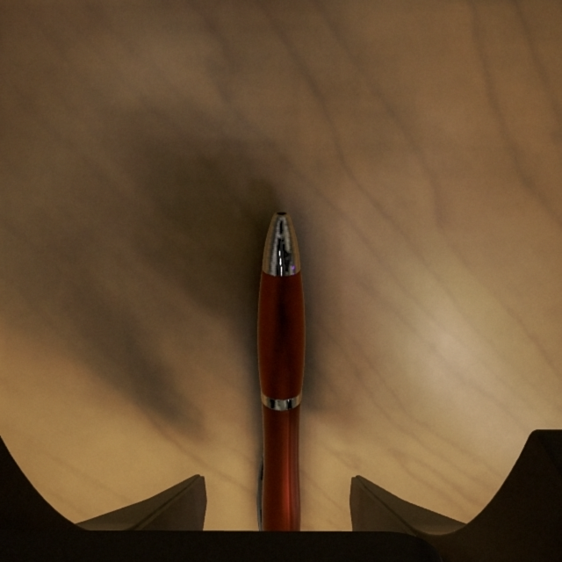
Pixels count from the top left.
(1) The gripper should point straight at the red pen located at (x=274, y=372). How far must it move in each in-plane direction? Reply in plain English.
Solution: That's 0.1 centimeters to the left and 3.4 centimeters up.
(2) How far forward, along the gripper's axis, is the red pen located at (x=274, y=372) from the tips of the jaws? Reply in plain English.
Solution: Around 1.1 centimeters forward.
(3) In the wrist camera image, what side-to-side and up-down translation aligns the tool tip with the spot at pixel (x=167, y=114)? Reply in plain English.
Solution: 2.7 centimeters to the left and 9.9 centimeters up.
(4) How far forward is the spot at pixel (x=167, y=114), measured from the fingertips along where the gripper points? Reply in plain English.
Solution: Approx. 3.0 centimeters.
